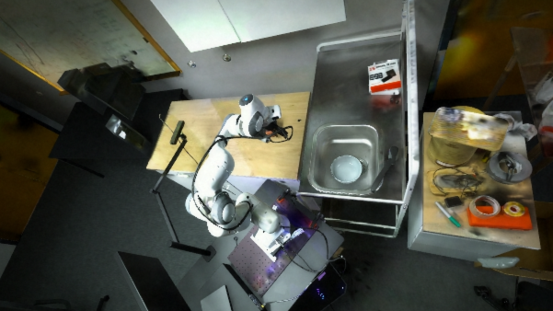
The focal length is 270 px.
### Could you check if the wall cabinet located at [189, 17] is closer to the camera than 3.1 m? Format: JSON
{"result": true}

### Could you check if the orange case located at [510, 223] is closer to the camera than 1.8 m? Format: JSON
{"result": true}

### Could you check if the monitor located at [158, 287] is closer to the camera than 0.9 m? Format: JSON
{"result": false}

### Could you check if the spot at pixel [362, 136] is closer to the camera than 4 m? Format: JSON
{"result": true}

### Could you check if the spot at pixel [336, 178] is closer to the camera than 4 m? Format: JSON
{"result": true}

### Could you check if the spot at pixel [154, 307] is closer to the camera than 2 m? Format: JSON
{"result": true}

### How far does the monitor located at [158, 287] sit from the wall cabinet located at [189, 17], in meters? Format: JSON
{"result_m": 1.45}

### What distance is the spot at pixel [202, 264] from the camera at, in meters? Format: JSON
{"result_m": 1.68}

